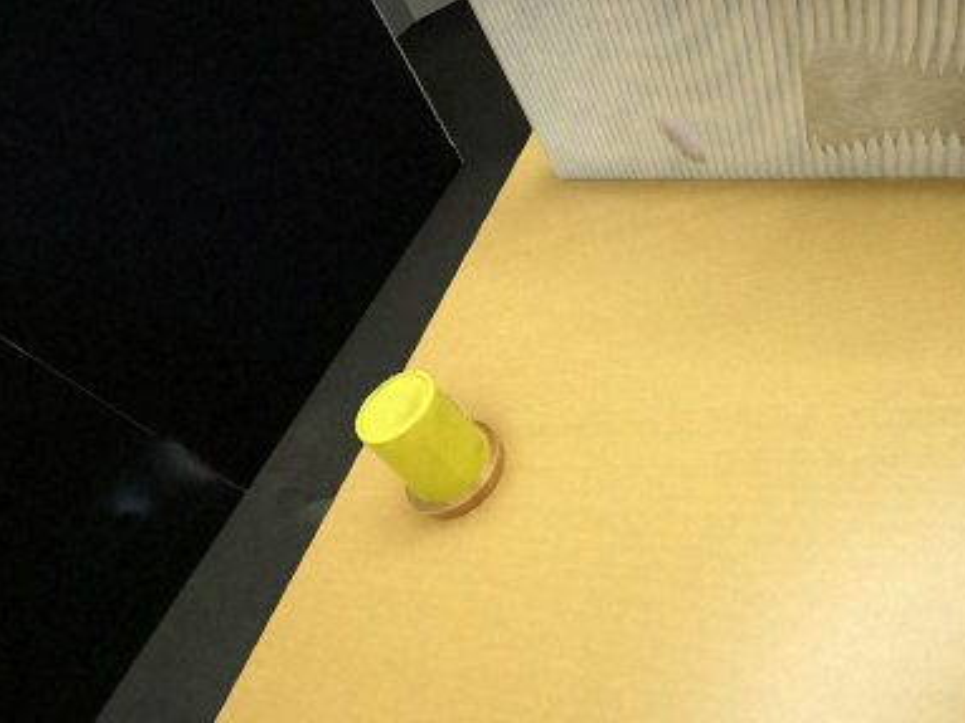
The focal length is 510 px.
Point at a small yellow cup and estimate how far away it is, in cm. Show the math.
Position in the image: (439, 459)
Edge pixels: (375, 390), (485, 500)
Span in the image = sqrt((485 - 375)^2 + (500 - 390)^2) = 156 px
True span: about 7.0 cm
Distance from the camera = focal length * true span / span in the image = 510 * 7.0 / 156 = 22.9 cm
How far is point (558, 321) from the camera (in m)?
0.30
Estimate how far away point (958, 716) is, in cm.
12.7
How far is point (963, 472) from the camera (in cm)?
16.3
